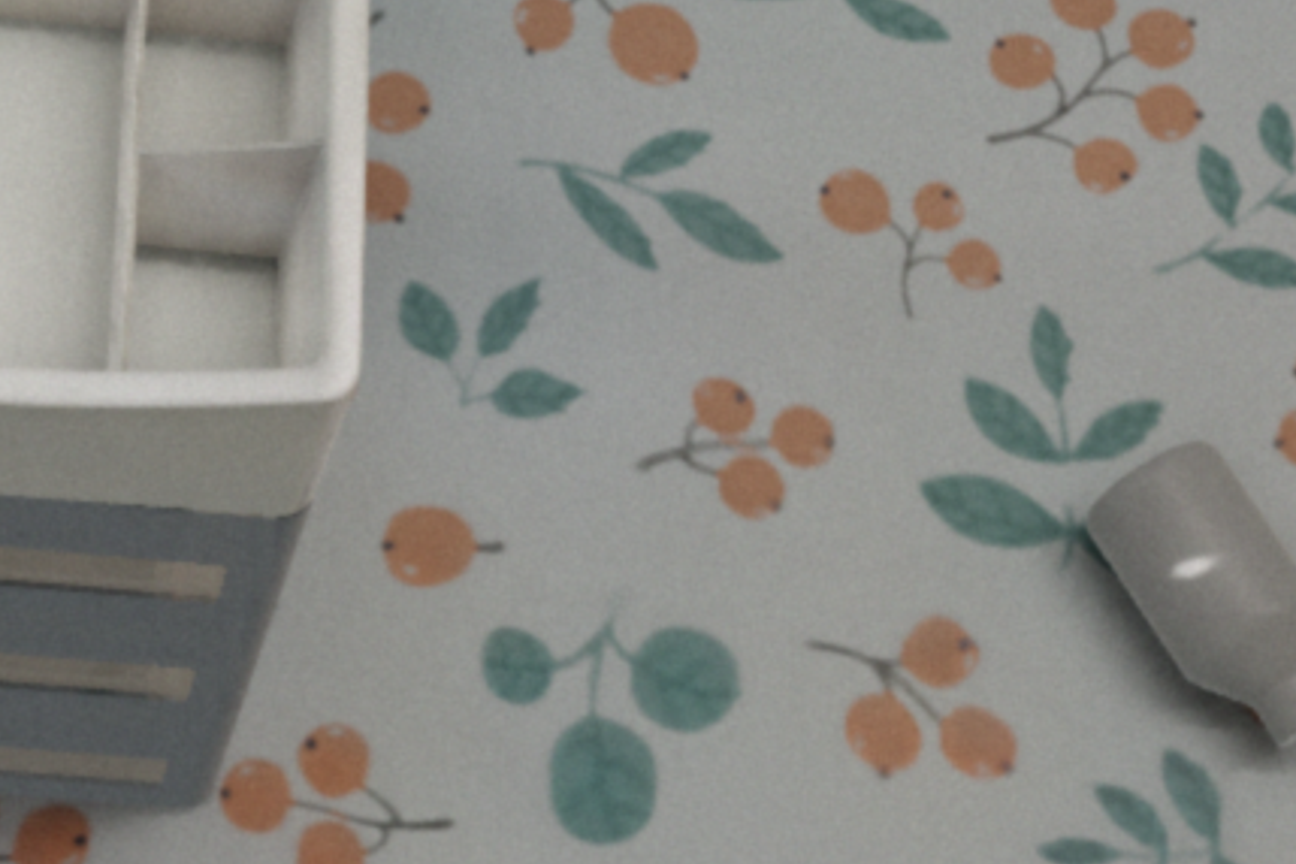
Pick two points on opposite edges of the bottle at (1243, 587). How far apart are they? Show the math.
True size ≈ 4.3 cm
Endpoints: (1163, 641), (1291, 555)
Size in pixels = √((1291 − 1163)² + (641 − 555)²) = 154 px
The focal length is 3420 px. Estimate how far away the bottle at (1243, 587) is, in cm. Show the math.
Depth = focal length × true size / size in pixels = 3420 × 4.3 / 154 = 95.5 cm
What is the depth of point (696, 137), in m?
1.072
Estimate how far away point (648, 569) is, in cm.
100.8
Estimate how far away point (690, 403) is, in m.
1.033
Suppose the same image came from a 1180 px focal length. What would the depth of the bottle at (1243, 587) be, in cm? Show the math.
Depth = focal length × true size / size in pixels = 1180 × 4.3 / 154 = 32.9 cm
